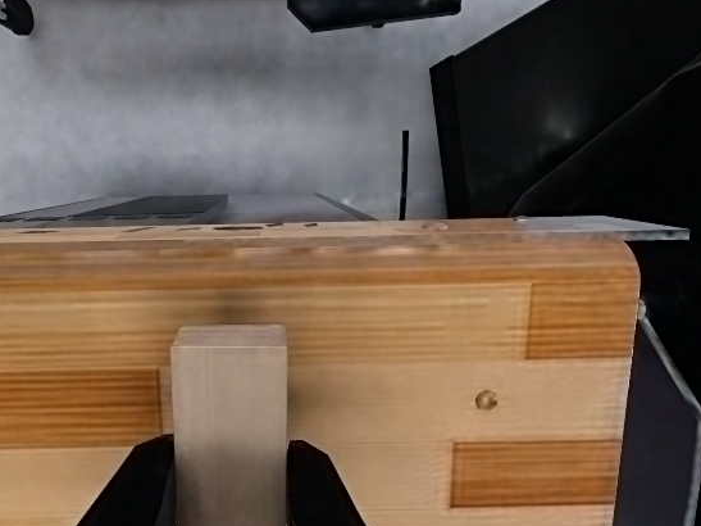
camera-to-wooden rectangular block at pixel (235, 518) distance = 114 mm
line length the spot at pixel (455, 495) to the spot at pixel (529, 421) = 40 mm
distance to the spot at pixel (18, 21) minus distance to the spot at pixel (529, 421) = 301 mm
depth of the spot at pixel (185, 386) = 102 mm
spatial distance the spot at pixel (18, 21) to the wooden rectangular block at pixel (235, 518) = 695 mm
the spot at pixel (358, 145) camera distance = 678 mm
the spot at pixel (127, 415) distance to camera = 150 mm
